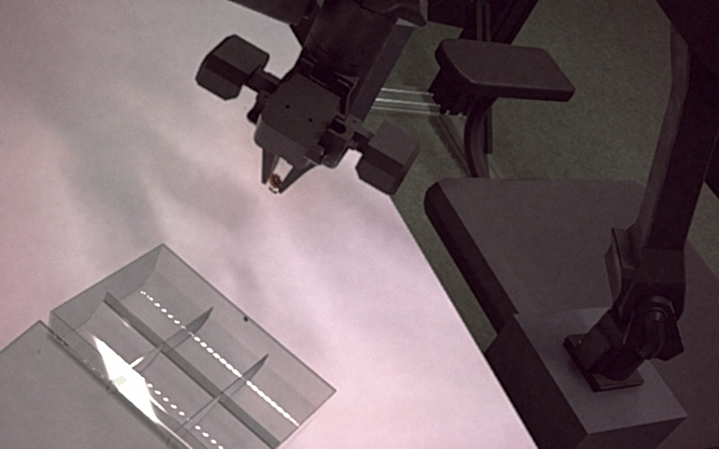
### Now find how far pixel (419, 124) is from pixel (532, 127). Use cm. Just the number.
35.9

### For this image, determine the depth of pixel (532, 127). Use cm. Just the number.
262.1

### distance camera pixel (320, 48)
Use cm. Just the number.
79.9

